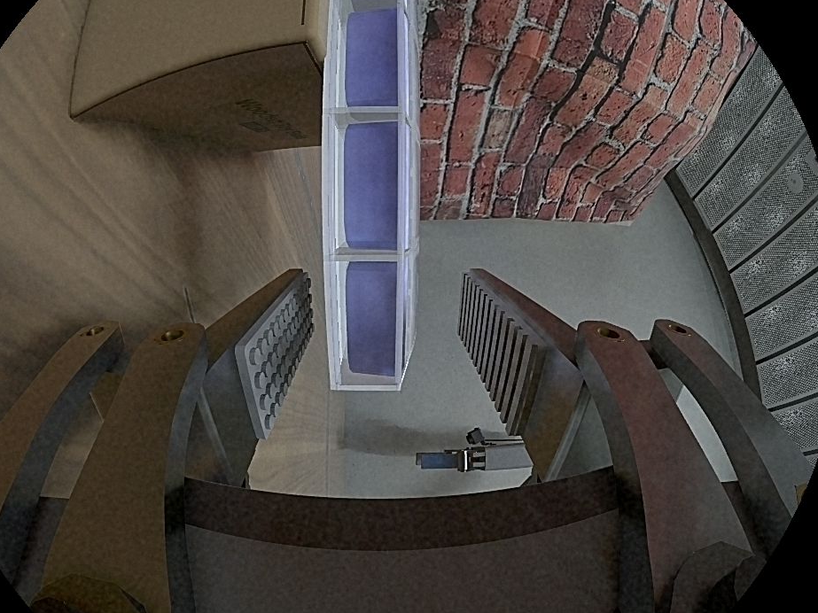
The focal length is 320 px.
Advance the TCP 9.4 inches along its approach direction: would it remain short of the spot at (315,492)?
no
Compute the x-y correction (end-effector frame, no approach) needed to point the gripper at the spot at (326,345).
left by 3.2 inches and down by 7.1 inches
how much further forward from the gripper tips to the spot at (326,345)
12.6 inches
tool tip to the spot at (167,206), distance please
3.6 inches
do i go right to grab the spot at (315,492)?
no
